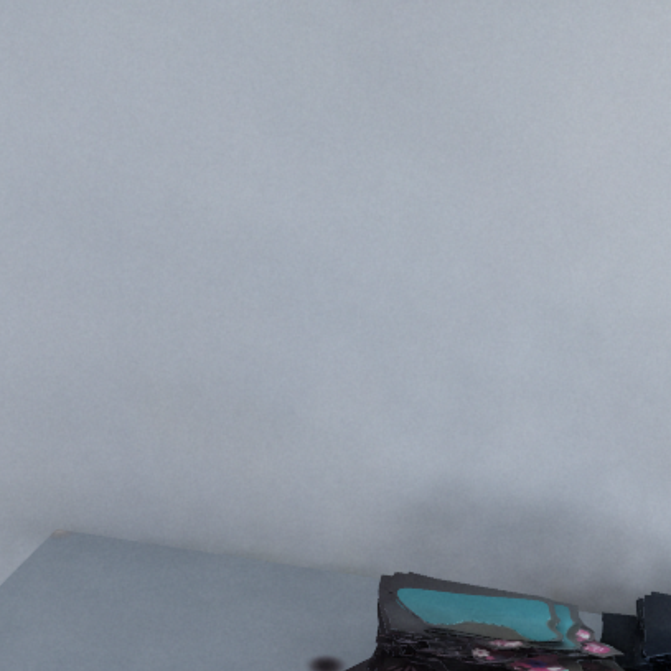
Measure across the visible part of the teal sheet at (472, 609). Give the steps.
Real size: about 27.6 cm
Endpoints: (394, 596), (556, 624)
Size in the image = sqrt((556 - 394)^2 + (624 - 596)^2) = 164 px
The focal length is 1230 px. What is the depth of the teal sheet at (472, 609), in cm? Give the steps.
Depth = focal length * real size / size in the image = 1230 * 27.6 / 164 = 207.0 cm
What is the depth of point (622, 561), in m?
2.34
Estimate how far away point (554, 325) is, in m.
2.20
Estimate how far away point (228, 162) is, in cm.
217.8
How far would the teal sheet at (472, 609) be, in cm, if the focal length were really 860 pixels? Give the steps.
Depth = focal length * real size / size in the image = 860 * 27.6 / 164 = 144.7 cm
